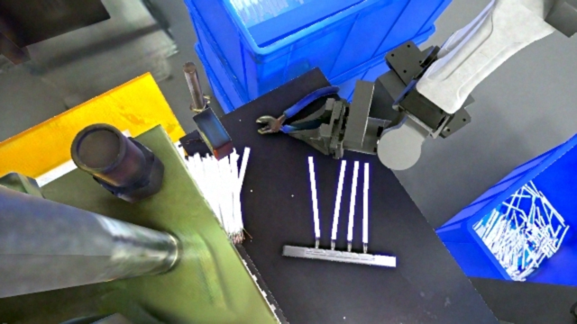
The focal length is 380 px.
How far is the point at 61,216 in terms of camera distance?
163 millimetres

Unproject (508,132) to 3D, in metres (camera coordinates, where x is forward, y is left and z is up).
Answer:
(1.790, -1.029, 0.137)

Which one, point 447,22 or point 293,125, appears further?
point 447,22

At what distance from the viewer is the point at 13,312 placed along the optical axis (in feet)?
1.193

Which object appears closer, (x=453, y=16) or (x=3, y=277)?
(x=3, y=277)

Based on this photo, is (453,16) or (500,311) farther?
(453,16)

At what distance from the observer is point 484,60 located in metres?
0.439

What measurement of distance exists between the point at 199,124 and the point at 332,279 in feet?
1.118

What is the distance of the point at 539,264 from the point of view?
1.644 metres

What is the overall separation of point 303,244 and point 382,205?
0.517 feet

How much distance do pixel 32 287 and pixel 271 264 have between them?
50.6 cm

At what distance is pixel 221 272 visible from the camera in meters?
0.389

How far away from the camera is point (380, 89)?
75.4 cm

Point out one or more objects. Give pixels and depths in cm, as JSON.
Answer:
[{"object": "blue handled cutting pliers", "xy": [274, 126], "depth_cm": 67.8}, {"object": "silver metal bar", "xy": [287, 250], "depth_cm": 63.0}]

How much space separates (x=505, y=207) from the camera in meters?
1.693

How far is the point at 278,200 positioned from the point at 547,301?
0.603 metres

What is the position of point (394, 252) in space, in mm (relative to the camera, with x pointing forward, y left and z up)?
(659, -183, -156)

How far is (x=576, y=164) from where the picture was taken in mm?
1506
